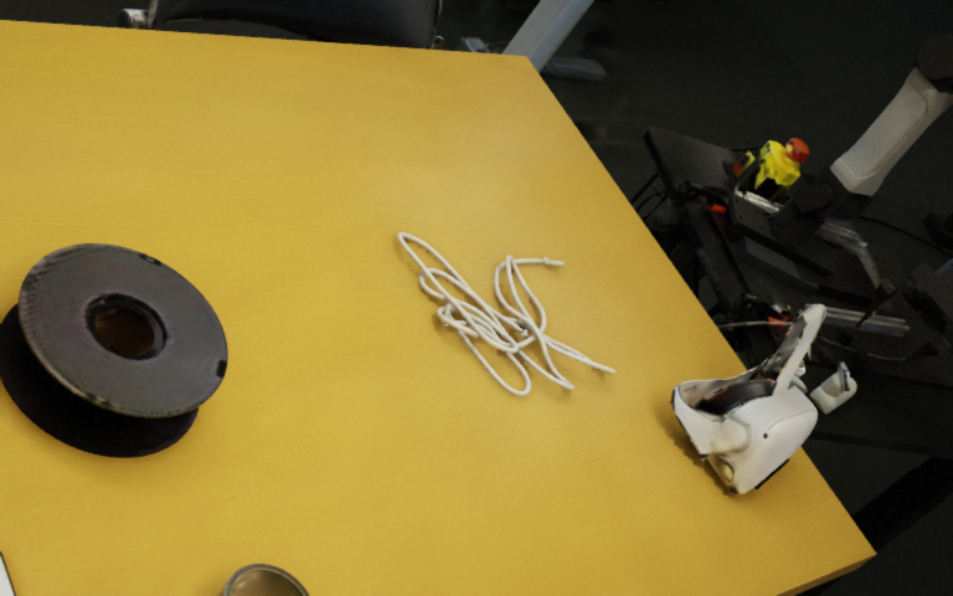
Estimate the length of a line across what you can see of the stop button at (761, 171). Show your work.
Actual size ≈ 10.5 cm
Edges: (734, 175), (799, 168)
Size in the image = √((799 − 734)² + (175 − 168)²) = 65 px
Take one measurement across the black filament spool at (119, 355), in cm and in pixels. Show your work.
Actual size ≈ 18.6 cm
Edges: (18, 302), (205, 401)
Size in the image = √((205 − 18)² + (401 − 302)²) = 212 px
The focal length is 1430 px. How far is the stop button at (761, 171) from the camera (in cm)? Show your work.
Distance = focal length × actual size / size in the image = 1430 × 10.5 / 65 = 231.0 cm
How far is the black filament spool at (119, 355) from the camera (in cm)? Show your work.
Distance = focal length × actual size / size in the image = 1430 × 18.6 / 212 = 125.5 cm
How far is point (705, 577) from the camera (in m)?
1.646
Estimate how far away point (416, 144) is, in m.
1.897
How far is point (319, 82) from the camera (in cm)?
186.6
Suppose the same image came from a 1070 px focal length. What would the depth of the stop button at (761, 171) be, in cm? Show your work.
Distance = focal length × actual size / size in the image = 1070 × 10.5 / 65 = 172.8 cm
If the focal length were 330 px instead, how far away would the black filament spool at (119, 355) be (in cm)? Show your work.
Distance = focal length × actual size / size in the image = 330 × 18.6 / 212 = 29.0 cm
